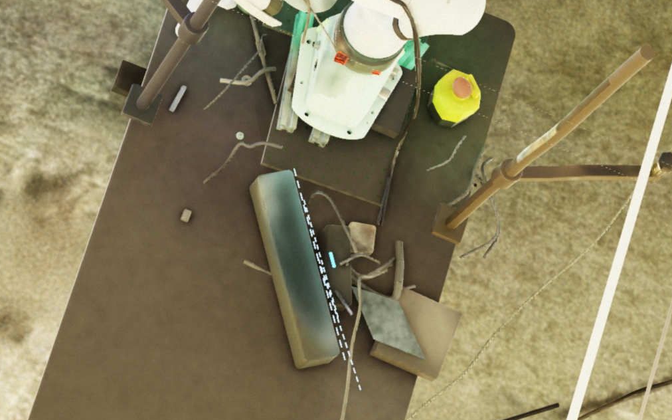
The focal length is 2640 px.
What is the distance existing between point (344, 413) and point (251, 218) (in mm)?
372

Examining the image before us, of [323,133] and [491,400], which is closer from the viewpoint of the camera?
[323,133]

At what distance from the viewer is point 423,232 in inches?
181.50

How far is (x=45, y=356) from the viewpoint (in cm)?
512.6

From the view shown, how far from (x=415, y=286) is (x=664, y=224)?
117.6 centimetres

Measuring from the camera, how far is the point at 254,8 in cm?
444.8

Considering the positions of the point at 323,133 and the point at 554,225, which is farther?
the point at 554,225

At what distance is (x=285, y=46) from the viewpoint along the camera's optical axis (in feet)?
15.211

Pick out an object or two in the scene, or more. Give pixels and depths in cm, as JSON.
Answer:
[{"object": "stop button", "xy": [444, 113], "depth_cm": 463.2}, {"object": "flat brown box", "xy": [430, 319], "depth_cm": 453.9}, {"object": "long rectangular box", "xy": [277, 211], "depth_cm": 447.8}, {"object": "sheet", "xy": [386, 321], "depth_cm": 451.3}]

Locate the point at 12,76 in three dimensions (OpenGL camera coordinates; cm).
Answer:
(-64.3, 26.5, -526.7)

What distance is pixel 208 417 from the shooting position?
440.7 centimetres

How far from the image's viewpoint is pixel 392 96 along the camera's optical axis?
4.600m

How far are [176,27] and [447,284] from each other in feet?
3.546

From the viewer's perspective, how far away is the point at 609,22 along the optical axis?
5.677 metres

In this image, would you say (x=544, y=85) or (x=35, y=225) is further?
(x=544, y=85)

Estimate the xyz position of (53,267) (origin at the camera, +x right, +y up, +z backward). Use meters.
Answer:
(-0.554, -0.113, -5.180)

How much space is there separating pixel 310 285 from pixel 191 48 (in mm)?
475

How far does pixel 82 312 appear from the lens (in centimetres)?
439.7
